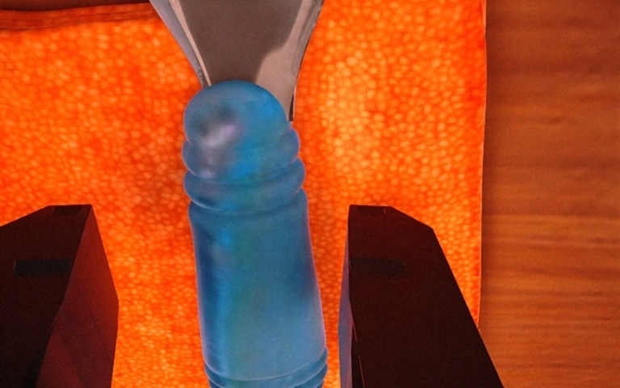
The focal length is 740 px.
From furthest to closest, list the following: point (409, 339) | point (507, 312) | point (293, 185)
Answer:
point (507, 312)
point (293, 185)
point (409, 339)

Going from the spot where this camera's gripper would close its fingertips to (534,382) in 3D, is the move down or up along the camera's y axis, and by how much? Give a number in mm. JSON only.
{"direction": "down", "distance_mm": 34}

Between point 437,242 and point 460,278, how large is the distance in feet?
0.12

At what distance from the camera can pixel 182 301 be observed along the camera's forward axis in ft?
0.44

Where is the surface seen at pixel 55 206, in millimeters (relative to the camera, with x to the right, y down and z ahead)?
(-34, 2, 98)

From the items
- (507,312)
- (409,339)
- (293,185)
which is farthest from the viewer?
(507,312)

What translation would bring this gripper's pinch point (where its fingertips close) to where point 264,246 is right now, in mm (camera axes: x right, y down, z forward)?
(5, -2, 0)

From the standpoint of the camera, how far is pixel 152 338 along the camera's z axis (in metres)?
0.14

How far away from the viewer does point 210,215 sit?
102 millimetres

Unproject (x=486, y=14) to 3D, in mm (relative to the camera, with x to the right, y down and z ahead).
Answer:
(25, -25, 103)

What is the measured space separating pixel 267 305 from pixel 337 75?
0.04m

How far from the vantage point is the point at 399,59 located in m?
0.10

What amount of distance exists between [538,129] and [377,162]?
2.8 cm

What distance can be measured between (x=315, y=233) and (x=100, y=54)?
44 millimetres

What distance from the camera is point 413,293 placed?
0.09 m

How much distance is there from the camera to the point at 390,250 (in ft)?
0.30

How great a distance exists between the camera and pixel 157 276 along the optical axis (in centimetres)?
12.9

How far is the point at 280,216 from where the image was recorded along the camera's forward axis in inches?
4.04

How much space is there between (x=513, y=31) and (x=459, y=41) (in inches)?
0.57

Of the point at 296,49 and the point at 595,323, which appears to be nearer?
the point at 296,49

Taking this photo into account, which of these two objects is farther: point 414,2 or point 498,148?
point 498,148

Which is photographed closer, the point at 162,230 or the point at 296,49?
the point at 296,49

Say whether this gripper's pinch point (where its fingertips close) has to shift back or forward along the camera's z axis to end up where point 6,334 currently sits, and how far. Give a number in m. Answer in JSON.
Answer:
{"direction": "back", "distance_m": 0.023}

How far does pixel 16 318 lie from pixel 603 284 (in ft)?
0.36

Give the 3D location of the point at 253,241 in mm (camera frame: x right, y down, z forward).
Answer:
(-8, 7, 103)

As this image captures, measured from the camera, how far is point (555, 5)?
102 mm

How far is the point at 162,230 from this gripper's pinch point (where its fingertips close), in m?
0.02
